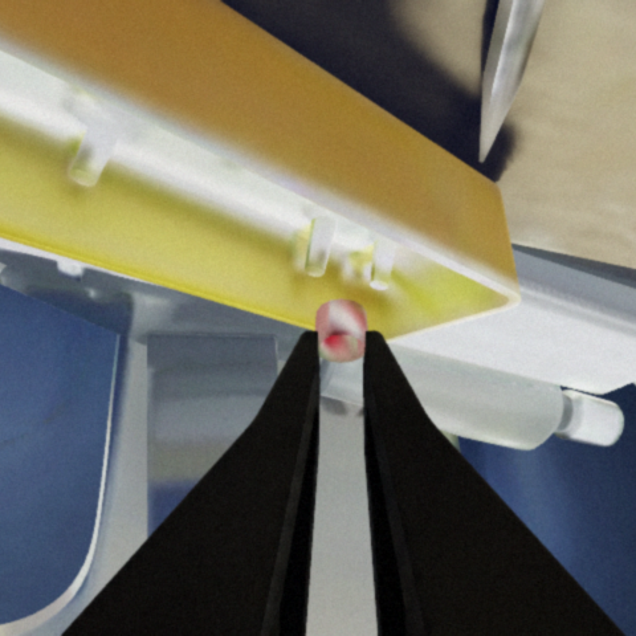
To get my fingers lined up with the screwdriver, which way and how far do I move sideways, in centimeters? 2.8 cm to the right.
How far ahead, along the approach direction, is the screwdriver from the gripper fingers, in centimeters? 2.1 cm.
